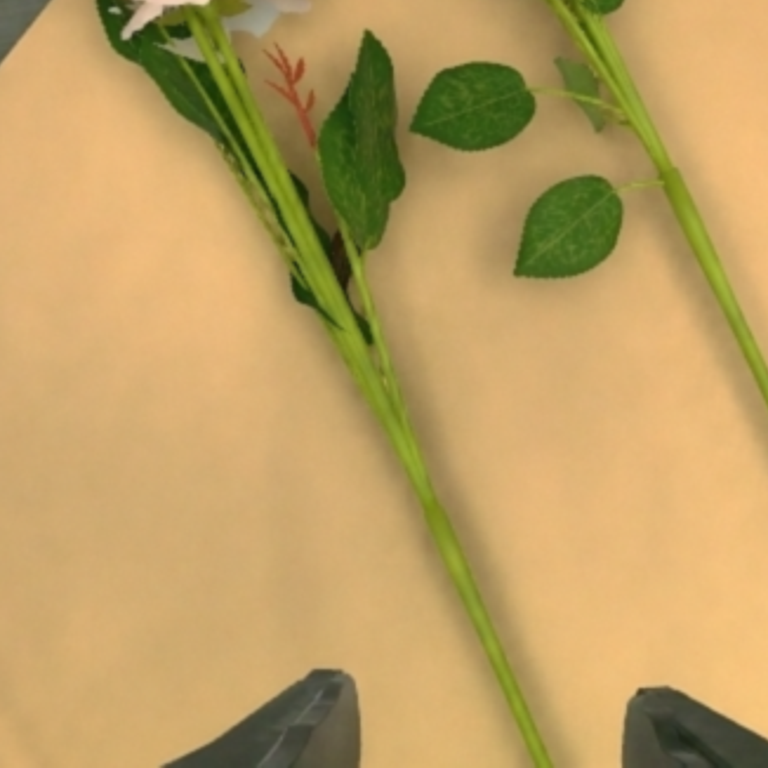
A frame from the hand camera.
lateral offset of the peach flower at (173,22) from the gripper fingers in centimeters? left 8.0
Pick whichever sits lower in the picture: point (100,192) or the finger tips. the finger tips
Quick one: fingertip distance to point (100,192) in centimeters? 21.7
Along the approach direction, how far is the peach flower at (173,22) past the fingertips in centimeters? 20.2
